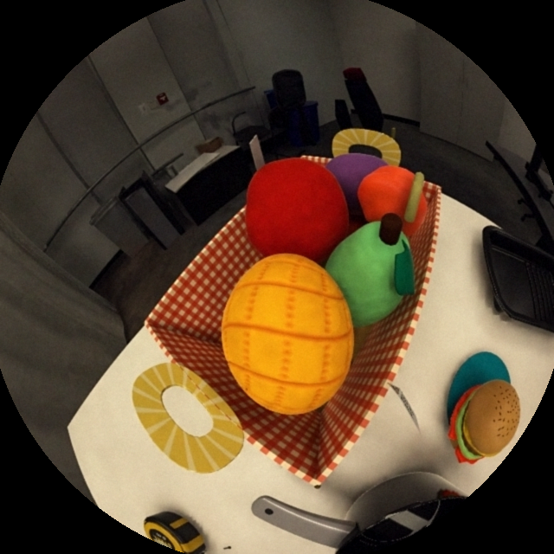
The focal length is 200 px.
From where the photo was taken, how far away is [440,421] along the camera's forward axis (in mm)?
114

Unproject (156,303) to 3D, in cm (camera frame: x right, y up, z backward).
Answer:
(-91.0, -19.9, -131.9)

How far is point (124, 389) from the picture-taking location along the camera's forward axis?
21.4 cm

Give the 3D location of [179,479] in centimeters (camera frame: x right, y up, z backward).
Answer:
(-11.8, -24.5, -13.2)

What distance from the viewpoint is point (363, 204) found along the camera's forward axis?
0.117 meters

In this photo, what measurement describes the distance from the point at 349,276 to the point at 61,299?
4.830 feet

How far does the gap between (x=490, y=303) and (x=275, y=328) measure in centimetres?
28.4

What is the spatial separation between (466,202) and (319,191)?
1.951 metres

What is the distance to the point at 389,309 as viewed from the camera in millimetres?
113

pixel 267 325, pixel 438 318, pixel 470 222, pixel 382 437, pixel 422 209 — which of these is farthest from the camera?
pixel 470 222

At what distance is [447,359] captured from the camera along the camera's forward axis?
14.4 centimetres

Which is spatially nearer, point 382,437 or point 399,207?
point 399,207

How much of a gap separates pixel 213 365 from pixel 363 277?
13.2cm

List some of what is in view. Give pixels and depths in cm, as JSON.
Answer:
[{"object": "green toy fruit", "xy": [366, 259], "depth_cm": 9.3}, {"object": "red toy fruit", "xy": [291, 216], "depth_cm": 11.5}, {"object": "orange toy fruit", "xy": [280, 370], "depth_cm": 6.7}, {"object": "toy burger", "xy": [470, 396], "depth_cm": 9.7}, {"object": "black baking tray", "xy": [503, 278], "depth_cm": 15.3}]

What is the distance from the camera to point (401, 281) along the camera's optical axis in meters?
0.087

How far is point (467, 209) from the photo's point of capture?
229 millimetres

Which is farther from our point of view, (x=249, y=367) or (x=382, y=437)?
(x=382, y=437)

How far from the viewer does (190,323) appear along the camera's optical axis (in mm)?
177
